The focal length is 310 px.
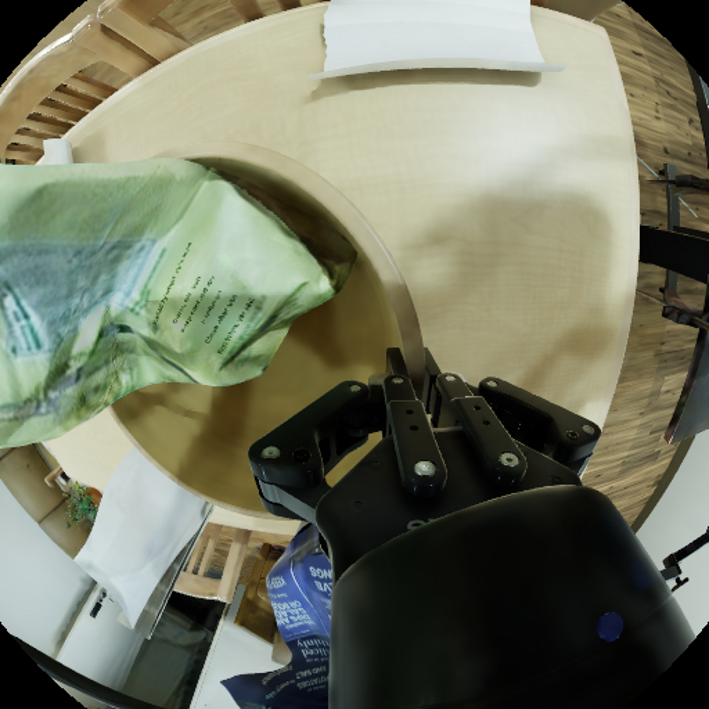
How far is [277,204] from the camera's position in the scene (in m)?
0.16

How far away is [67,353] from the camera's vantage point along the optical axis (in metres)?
0.10

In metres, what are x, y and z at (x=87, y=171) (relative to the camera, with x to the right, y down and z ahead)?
(-0.094, -0.064, 0.064)

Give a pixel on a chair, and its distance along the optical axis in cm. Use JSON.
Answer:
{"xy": [215, 586], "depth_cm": 55.6}

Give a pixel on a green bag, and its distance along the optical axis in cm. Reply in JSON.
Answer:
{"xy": [99, 269], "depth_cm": 10.1}

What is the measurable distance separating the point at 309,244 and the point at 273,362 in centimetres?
15.1

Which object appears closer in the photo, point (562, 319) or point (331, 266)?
point (331, 266)

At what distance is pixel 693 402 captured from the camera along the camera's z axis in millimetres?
263

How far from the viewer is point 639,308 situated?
0.93 meters

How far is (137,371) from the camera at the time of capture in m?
0.18

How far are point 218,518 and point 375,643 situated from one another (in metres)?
0.60

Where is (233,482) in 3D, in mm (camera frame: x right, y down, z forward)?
(-113, 119, 252)

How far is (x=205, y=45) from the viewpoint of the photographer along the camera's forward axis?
17.7 centimetres

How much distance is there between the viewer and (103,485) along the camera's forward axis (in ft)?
1.81

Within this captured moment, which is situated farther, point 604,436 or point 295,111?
point 604,436

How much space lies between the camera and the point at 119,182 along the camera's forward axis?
8.3cm

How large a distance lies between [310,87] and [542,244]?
26.3 centimetres

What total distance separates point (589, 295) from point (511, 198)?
0.442 feet

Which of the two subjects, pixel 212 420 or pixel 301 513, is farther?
pixel 212 420
